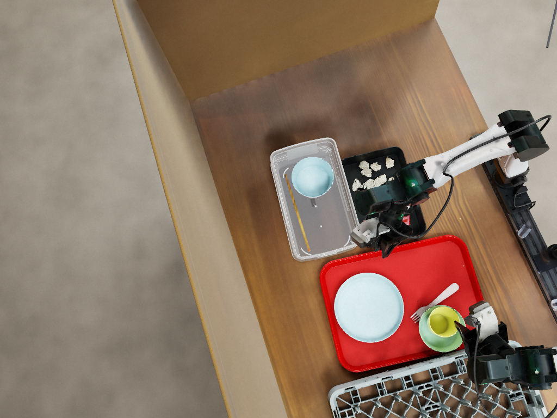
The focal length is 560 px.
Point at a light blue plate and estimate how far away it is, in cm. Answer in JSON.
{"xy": [376, 308], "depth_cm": 151.1}
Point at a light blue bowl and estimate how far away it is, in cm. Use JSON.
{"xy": [314, 179], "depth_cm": 161.3}
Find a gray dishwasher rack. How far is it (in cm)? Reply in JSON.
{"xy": [451, 356], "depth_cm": 139.9}
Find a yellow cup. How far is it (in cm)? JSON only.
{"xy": [447, 317], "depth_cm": 147.0}
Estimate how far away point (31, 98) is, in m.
2.634
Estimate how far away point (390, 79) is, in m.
1.688
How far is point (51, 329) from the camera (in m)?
2.345
